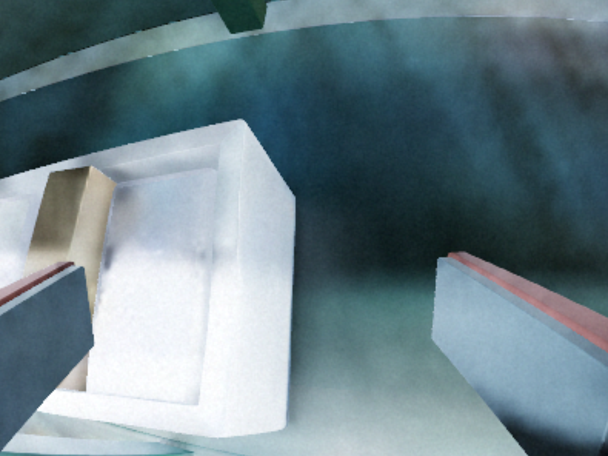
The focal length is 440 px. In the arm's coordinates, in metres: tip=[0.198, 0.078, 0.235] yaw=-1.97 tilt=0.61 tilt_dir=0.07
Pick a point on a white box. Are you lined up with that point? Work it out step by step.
White box: pixel (247, 379)
Going straight down, the gripper lands at: (363, 354)
Error right in the picture ≈ -0.051 m
Error up in the picture ≈ -0.017 m
Picture right, in the arm's axes = (cos(yaw), sin(yaw)) = (cos(-1.97), sin(-1.97)) = (-0.389, -0.921)
Picture up, in the arm's axes = (-sin(yaw), cos(yaw)) = (0.921, -0.389)
Move = error right · picture right + error up · picture up = -0.051 · (-0.389, -0.921) + (-0.017) · (0.921, -0.389) = (0.004, 0.054) m
New position = tip + move = (0.198, 0.078) + (0.004, 0.054) = (0.202, 0.132) m
Distance to move = √(0.004² + 0.054²) = 0.054 m
Lined up (within 0.02 m)? 0.054 ≥ 0.02, so no
